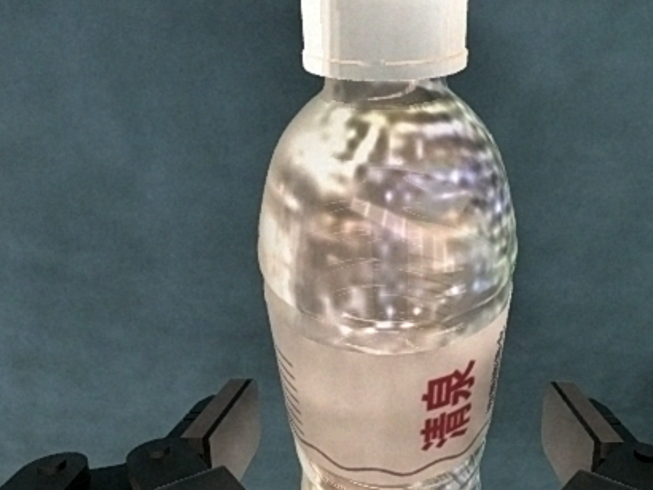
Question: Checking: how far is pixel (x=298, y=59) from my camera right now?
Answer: 132 mm

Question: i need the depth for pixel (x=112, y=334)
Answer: 185 mm

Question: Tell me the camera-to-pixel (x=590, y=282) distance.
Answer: 150 mm

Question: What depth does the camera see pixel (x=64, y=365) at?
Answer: 195 mm

